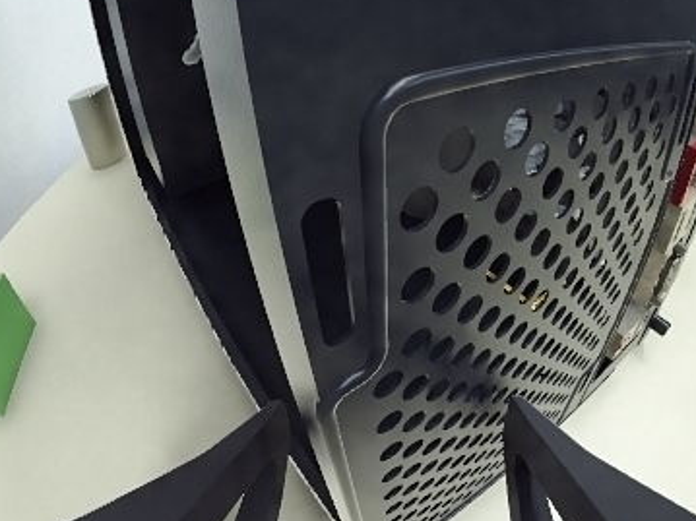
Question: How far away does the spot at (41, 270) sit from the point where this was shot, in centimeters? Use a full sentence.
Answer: The distance between the lens and the spot at (41, 270) is 31.0 cm.

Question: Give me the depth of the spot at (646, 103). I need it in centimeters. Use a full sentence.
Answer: Measured from the camera, the spot at (646, 103) is 6.9 cm away.

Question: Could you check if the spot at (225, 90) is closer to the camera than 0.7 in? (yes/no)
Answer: no

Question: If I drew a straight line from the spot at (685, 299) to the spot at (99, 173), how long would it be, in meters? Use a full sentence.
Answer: As the crow flies, the spot at (685, 299) to the spot at (99, 173) is 0.550 m.

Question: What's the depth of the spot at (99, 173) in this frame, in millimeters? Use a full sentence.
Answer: Seen from the camera, the spot at (99, 173) lies at a depth of 441 mm.

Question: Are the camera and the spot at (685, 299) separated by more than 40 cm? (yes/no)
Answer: no

